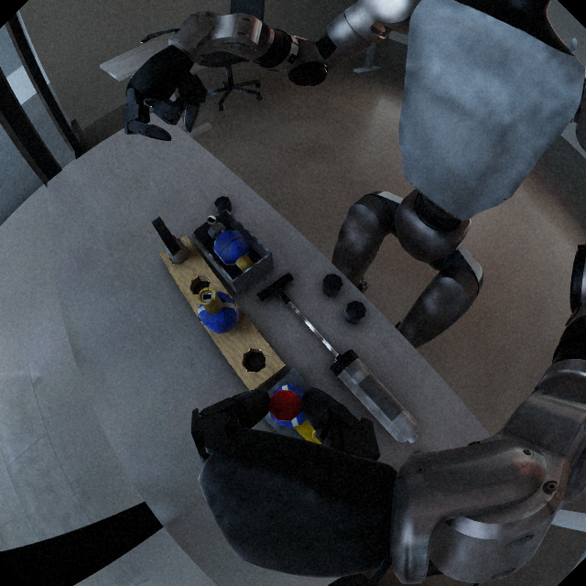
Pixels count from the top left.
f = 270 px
Question: From where the camera is, is the valve key at (287, 406) the more distant one compared to the dust cap at (334, 280)? Yes or no?
Answer: No.

Question: At what distance from the camera does the spot at pixel (294, 173) appear?
Answer: 1563 mm.

Question: The spot at pixel (185, 179) is how far from the camera?
Answer: 519 mm.

Question: For the spot at pixel (501, 239) and the spot at pixel (298, 310), which is farther from the camera?
Answer: The spot at pixel (501, 239).

Question: Could you figure out which of the spot at pixel (493, 111) and the spot at pixel (390, 158) is farther away?
Answer: The spot at pixel (390, 158).

Question: Distance of the spot at pixel (475, 70) from the lens?
Answer: 159 mm.

